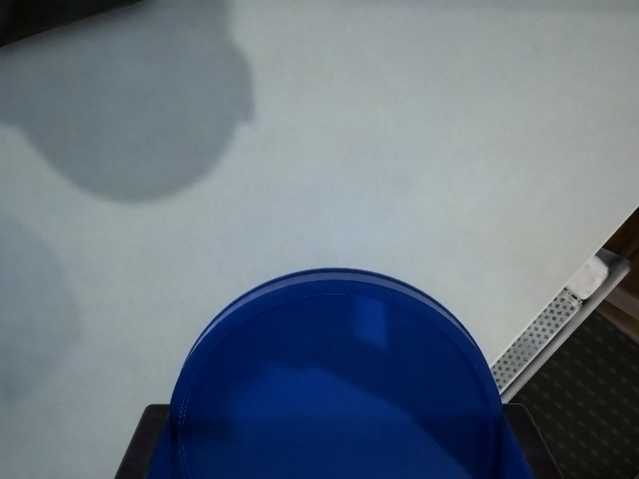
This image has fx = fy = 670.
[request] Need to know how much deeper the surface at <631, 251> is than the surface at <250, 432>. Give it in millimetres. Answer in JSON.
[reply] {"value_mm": 354}
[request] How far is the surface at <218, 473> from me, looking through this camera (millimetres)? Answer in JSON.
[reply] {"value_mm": 158}
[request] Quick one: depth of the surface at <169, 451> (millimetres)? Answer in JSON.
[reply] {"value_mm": 153}
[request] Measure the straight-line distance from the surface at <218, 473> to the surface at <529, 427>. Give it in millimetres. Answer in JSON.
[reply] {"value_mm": 72}
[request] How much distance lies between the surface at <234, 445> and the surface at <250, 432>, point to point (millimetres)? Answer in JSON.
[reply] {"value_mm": 5}
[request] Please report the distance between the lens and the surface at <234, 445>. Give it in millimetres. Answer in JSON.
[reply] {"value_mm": 157}
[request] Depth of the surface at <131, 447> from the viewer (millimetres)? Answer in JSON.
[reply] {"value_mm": 141}
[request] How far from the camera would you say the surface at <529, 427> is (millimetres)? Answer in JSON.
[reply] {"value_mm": 148}
